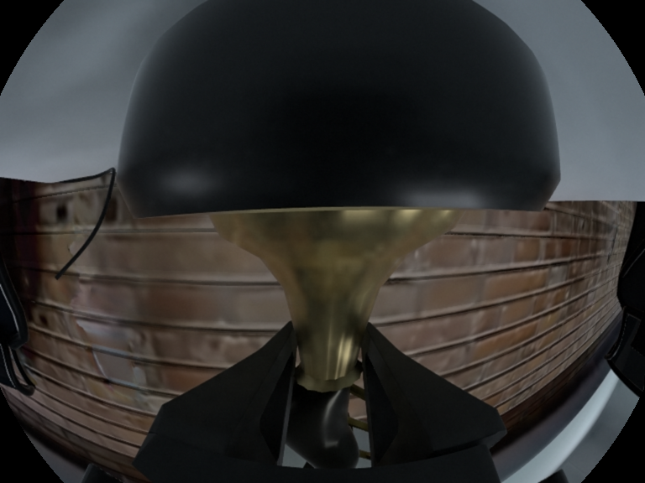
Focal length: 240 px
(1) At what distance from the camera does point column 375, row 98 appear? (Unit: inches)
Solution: approximately 0.7 inches
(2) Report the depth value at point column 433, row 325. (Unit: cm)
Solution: approximately 31.1 centimetres
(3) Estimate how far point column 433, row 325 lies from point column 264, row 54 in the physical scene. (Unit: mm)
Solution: approximately 363 millimetres
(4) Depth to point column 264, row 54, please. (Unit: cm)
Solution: approximately 1.8 centimetres
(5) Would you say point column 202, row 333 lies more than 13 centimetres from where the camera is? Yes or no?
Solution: yes
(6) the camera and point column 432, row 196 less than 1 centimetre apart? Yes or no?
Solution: no
